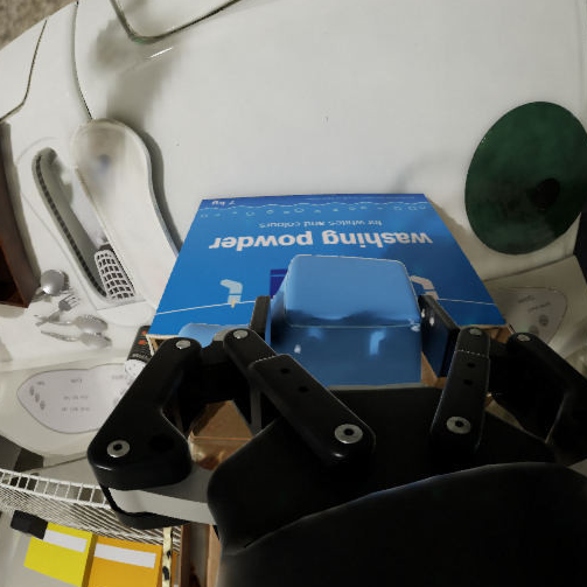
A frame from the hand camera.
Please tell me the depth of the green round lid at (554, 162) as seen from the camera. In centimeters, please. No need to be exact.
About 39 cm.

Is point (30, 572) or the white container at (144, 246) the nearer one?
The white container at (144, 246).

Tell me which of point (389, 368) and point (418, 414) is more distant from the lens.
Point (389, 368).

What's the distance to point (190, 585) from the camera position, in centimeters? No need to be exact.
About 27 cm.

